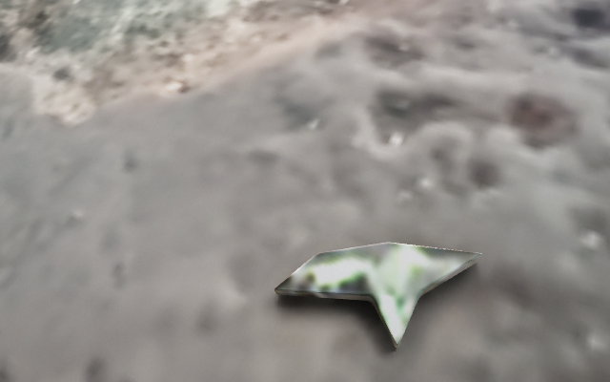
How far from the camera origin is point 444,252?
13.1 cm

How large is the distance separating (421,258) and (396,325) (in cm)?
2.5

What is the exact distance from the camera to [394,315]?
124 mm

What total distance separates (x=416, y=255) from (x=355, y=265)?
0.072 feet

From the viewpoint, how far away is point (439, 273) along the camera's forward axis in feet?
0.419

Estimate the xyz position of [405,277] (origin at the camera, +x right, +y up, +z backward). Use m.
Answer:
(0.035, -0.030, -0.129)

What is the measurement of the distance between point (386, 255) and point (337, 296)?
0.023 meters

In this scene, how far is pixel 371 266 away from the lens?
0.133 m

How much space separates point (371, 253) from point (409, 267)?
0.014m

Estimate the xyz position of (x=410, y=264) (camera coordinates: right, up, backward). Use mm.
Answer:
(37, -26, -131)

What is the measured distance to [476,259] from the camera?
0.425ft

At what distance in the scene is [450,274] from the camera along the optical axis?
0.128 metres

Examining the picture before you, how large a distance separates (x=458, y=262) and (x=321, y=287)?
4.8cm

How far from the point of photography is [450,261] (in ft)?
0.424

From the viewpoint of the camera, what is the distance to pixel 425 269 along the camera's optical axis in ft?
0.424

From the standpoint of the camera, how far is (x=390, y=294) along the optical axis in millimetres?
127

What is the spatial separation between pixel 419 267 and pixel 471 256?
18 millimetres

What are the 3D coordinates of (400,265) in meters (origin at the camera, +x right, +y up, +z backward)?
(0.034, -0.026, -0.131)
